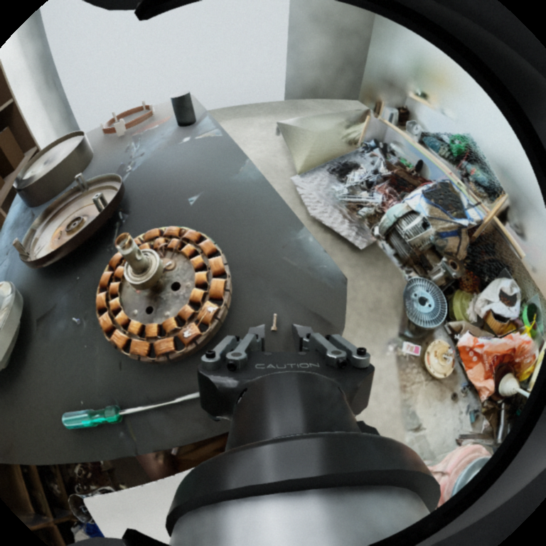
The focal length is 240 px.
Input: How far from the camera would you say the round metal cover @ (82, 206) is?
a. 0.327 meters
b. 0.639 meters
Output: a
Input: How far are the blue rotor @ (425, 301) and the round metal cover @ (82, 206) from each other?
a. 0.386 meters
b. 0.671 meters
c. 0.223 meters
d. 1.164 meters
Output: d
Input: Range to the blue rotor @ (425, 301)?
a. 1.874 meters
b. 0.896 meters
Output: b
